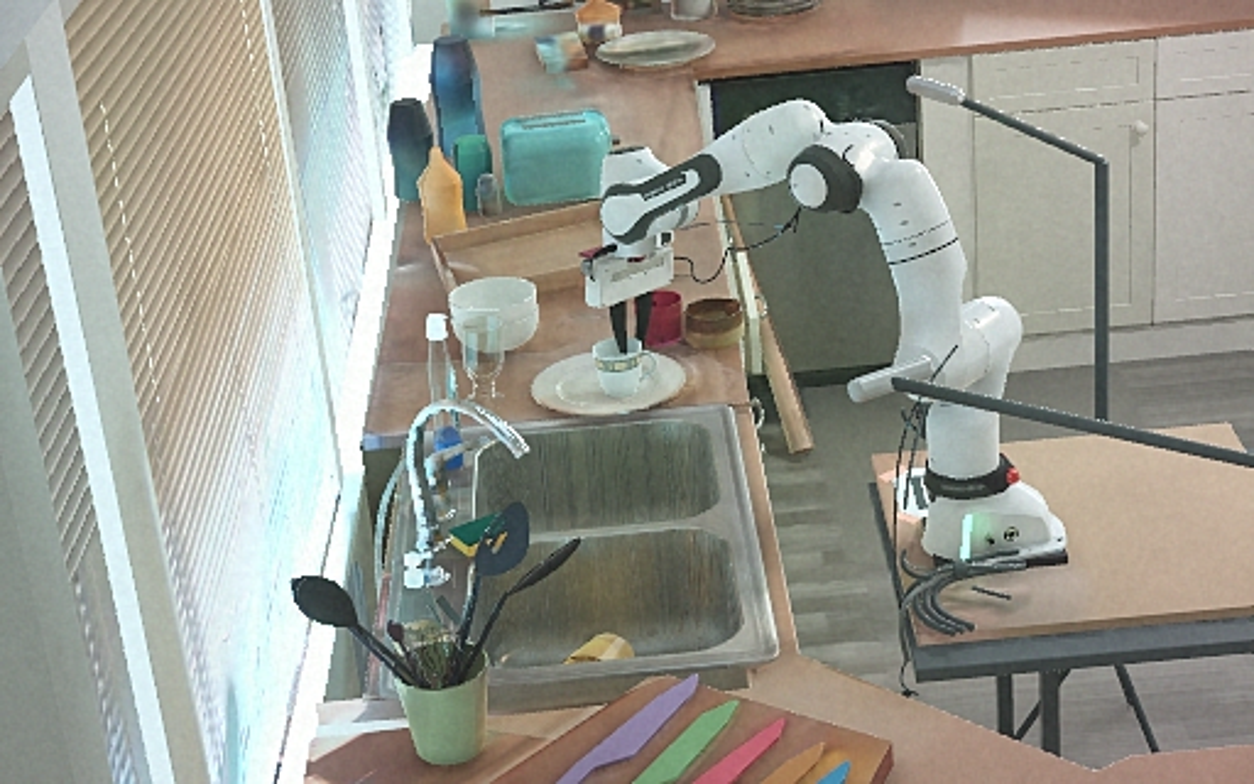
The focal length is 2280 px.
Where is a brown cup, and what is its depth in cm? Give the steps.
Pixel: (726, 322)
Endpoints: (683, 323), (743, 323)
Apparent span = 743 − 683 = 60 px
Physical span ≈ 10.6 cm
Distance = focal length × physical span / apparent span = 2280 × 10.6 / 60 = 402.8 cm
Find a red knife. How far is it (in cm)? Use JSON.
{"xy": [738, 763], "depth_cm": 280.1}
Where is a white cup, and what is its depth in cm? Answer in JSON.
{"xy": [611, 363], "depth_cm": 385.2}
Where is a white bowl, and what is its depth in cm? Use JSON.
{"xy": [520, 302], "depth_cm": 408.1}
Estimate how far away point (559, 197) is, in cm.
481.5
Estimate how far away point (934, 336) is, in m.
3.39
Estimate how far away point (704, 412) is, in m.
3.83
